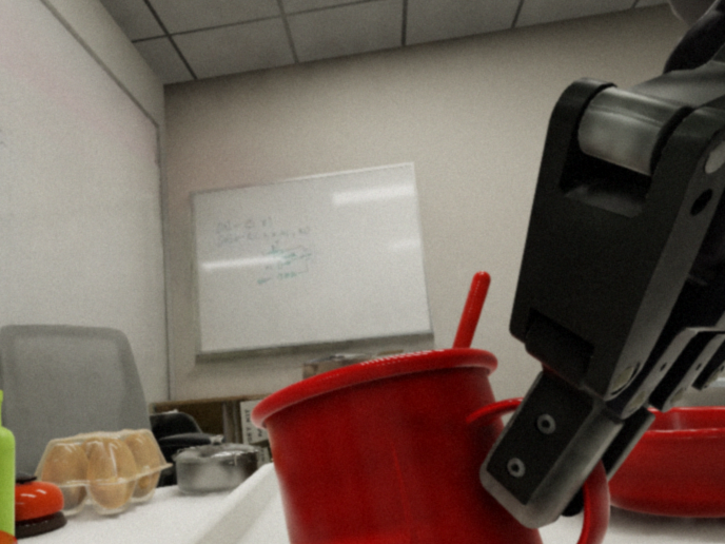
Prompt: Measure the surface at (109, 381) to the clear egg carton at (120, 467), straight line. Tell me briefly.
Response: ~138.3 centimeters

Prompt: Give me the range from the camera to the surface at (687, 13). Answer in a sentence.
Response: It's roughly 14.2 centimeters from the lens.

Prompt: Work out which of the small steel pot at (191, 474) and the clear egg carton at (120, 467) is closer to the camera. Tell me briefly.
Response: The clear egg carton.

